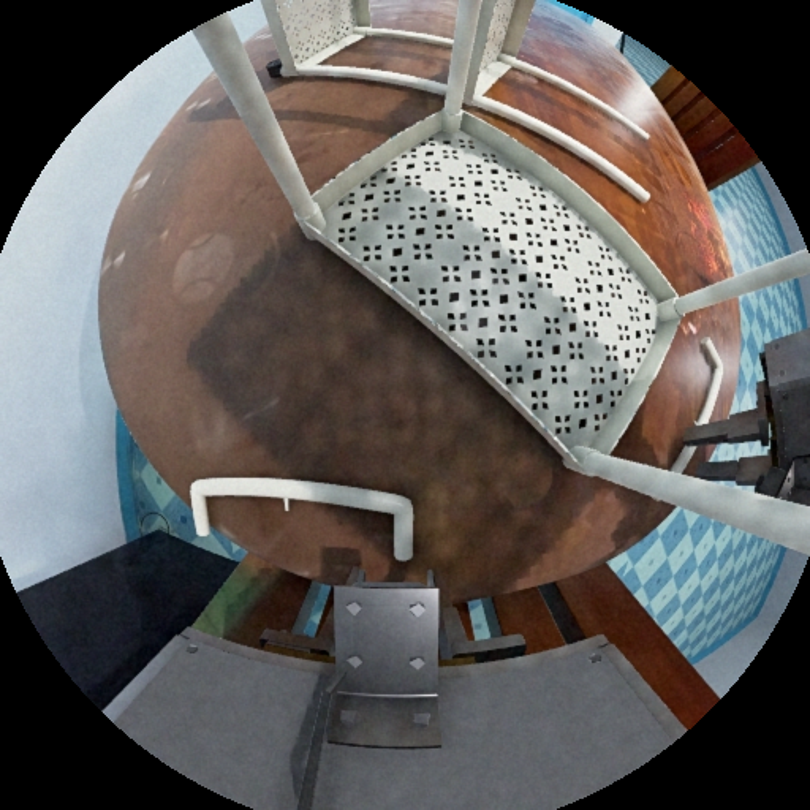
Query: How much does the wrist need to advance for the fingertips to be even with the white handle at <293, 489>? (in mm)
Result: Still 50 mm.
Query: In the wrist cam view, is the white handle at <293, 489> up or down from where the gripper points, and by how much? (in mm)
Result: Moving 39 mm up aligns it.
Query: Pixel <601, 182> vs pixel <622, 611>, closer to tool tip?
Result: Pixel <622, 611> is nearest.
